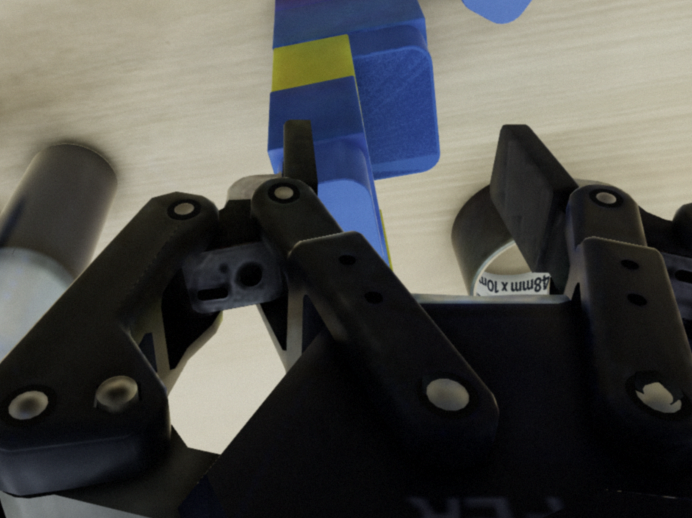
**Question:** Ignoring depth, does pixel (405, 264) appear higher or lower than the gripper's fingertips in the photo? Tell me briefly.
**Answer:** Pixel (405, 264) is lower in the photo.

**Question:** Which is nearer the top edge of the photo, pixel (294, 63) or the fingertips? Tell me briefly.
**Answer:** Pixel (294, 63) is nearer the top of the photo than the fingertips.

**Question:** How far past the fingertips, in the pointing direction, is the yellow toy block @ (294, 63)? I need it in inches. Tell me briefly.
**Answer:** About 3.3 inches.

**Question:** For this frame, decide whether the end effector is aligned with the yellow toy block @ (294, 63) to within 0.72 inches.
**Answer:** No

